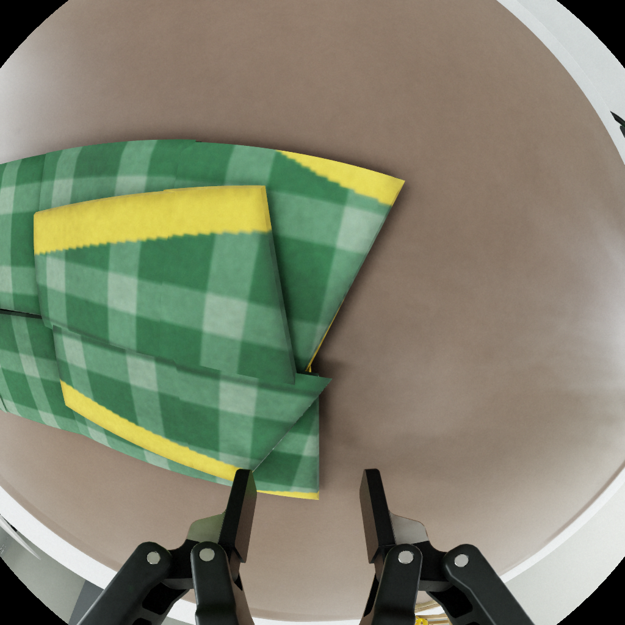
Find which of the spot at pixel column 304, row 488 and the spot at pixel column 52, row 323 lies farther from the camera.
a. the spot at pixel column 52, row 323 b. the spot at pixel column 304, row 488
b

what is distance of the spot at pixel column 201, row 238 to the camera
a. 0.04 meters b. 0.14 meters c. 0.03 meters d. 0.08 meters
d

Camera distance of the spot at pixel column 246, row 186?
a. 0.32 meters b. 0.15 meters c. 0.07 meters
c

Is the spot at pixel column 235, row 549 less than 0.043 meters away from where the picture was taken?
a. Yes b. No
b

I'd like the distance from the camera to the spot at pixel column 434, row 440.
a. 0.09 meters b. 0.13 meters
b

Quick one: depth of the spot at pixel column 390, row 390?
a. 0.03 meters b. 0.06 meters c. 0.11 meters
c

How distant is the spot at pixel column 434, row 440 from the spot at pixel column 52, row 323?
a. 0.20 meters b. 0.09 meters c. 0.43 meters d. 0.94 meters
a

what is distance between the spot at pixel column 304, row 488 and the spot at pixel column 201, row 238
a. 0.24 meters b. 0.13 meters
b

